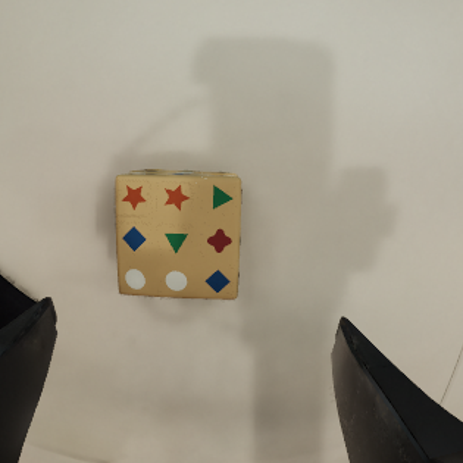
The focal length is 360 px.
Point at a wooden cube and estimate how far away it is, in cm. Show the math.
Position in the image: (168, 216)
Opposite edges: (174, 298), (179, 170)
Apparent size = sqrt((179 - 174)^2 + (298 - 170)^2) = 128 px
Physical size: about 5.9 cm
Distance = focal length * physical size / apparent size = 360 * 5.9 / 128 = 16.6 cm
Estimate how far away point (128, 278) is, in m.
0.16
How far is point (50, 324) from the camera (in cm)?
9.5
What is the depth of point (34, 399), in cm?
8.0
